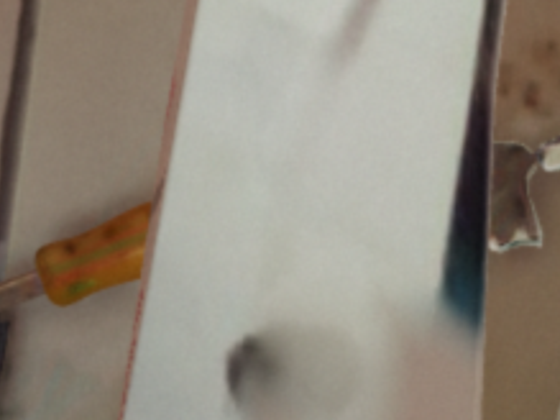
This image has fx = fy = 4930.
Operator: Which is further off, the yellow handled screwdriver seen at [72, 259] or the surface at [407, 44]?
Robot: The more distant is the yellow handled screwdriver seen at [72, 259].
Operator: From the camera, how far is the surface at [241, 218]? Roughly is fine.
Robot: I'd say 1.14 m.
Operator: quick check: the surface at [405, 362] or the surface at [118, 44] closer to cam?
Robot: That would be the surface at [405, 362].
Operator: What's the camera depth reading for the surface at [157, 249]? Roughly is fine.
Robot: About 1.14 m.
Operator: How much is the distance from the surface at [241, 218] to the yellow handled screwdriver seen at [72, 259]? Roughly is fine.
Robot: 0.21 m or so.
Operator: What is the distance between the camera and the surface at [415, 65]? Roughly is fine.
Robot: Somewhere near 1.15 m.
